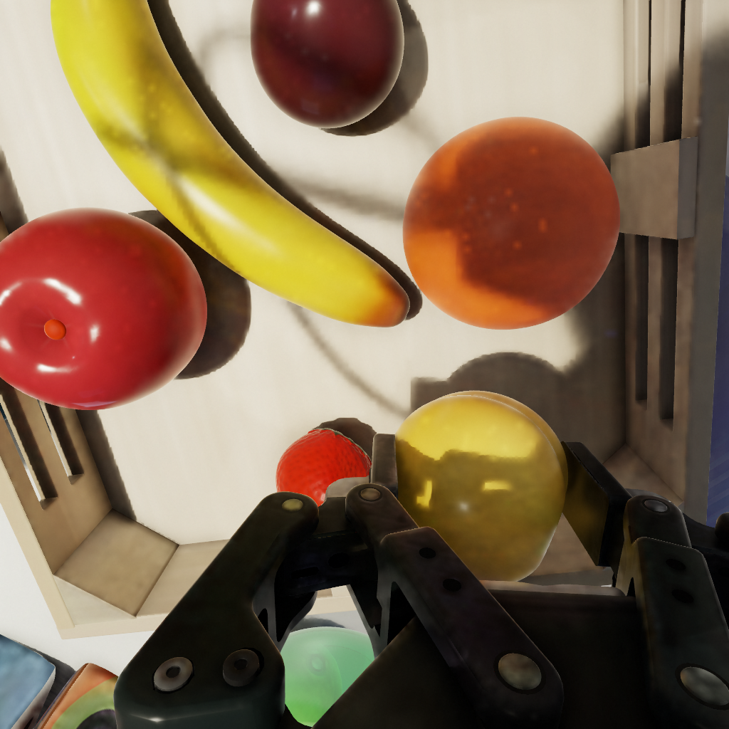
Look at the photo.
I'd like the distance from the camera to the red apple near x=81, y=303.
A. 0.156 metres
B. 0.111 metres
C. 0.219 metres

A

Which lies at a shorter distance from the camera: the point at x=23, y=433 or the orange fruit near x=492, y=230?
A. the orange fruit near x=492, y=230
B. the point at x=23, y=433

A

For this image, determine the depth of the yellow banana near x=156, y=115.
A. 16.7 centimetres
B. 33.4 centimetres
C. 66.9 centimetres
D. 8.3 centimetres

A

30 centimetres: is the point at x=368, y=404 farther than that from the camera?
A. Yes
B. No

B

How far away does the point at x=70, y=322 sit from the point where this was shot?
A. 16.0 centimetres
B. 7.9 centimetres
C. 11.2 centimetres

A

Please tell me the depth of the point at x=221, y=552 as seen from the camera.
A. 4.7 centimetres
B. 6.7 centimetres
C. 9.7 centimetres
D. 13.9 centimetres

C

